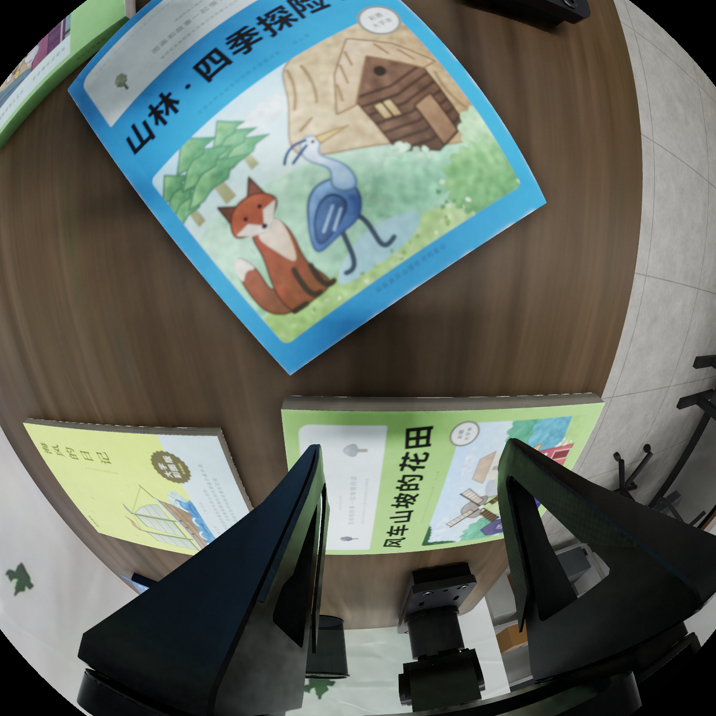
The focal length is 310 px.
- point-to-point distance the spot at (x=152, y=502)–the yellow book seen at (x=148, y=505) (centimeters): 1.1
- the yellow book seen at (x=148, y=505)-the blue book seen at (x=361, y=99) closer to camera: blue book
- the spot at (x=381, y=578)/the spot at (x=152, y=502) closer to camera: spot at (x=152, y=502)
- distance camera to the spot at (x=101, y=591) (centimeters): 26.6
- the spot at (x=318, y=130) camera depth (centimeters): 10.0
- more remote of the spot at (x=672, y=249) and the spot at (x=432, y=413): spot at (x=672, y=249)
